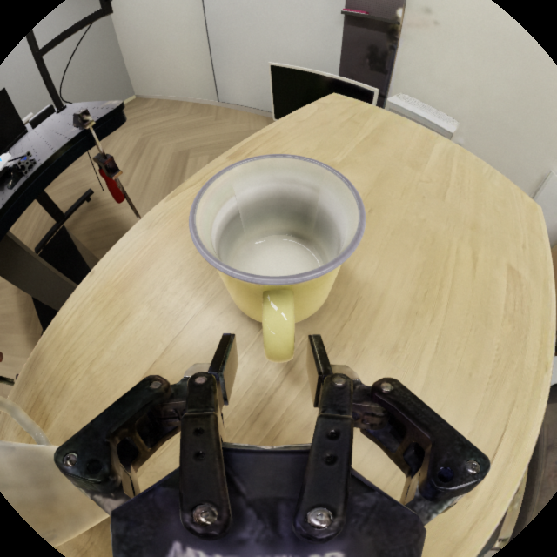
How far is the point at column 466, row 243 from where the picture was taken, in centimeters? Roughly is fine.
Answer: 22 cm
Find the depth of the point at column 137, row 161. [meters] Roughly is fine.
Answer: 1.45 m
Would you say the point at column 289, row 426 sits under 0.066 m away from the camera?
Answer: No
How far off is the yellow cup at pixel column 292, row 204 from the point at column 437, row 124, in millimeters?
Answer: 1056 mm
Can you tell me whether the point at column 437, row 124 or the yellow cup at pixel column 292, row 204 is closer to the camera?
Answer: The yellow cup at pixel column 292, row 204
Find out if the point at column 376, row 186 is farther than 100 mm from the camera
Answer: Yes
